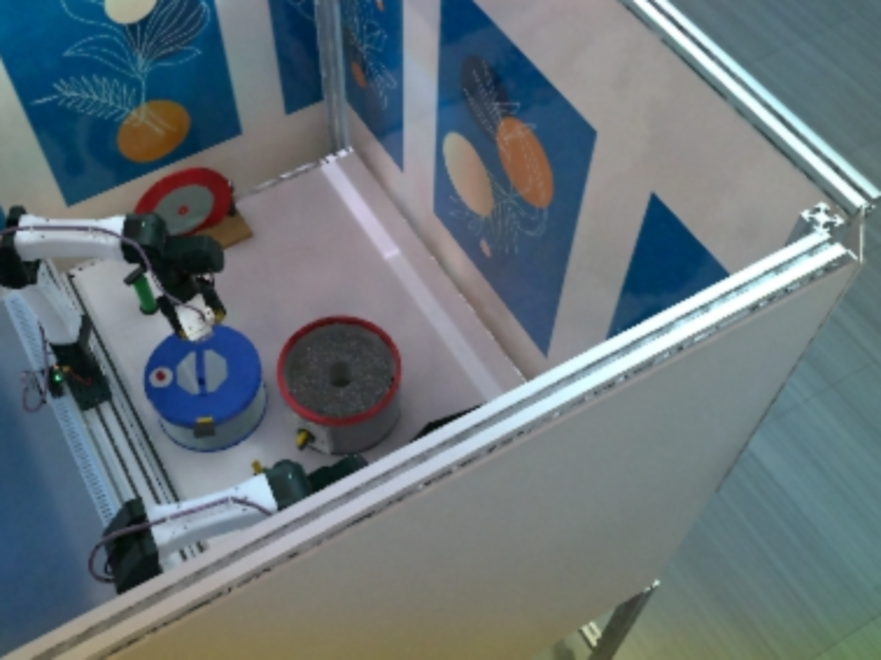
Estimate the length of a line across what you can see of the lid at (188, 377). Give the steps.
Real size ≈ 21.9 cm
Edges: (144, 386), (258, 364)
Size in the image = √((258 - 144)² + (386 - 364)²) = 116 px
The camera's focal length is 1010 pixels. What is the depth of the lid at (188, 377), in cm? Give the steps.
Depth = focal length · real size / size in the image = 1010 · 21.9 / 116 = 190.7 cm
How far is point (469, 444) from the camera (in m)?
0.92
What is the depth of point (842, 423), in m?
2.83
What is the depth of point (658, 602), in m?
2.57
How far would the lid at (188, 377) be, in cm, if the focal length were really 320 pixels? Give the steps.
Depth = focal length · real size / size in the image = 320 · 21.9 / 116 = 60.4 cm
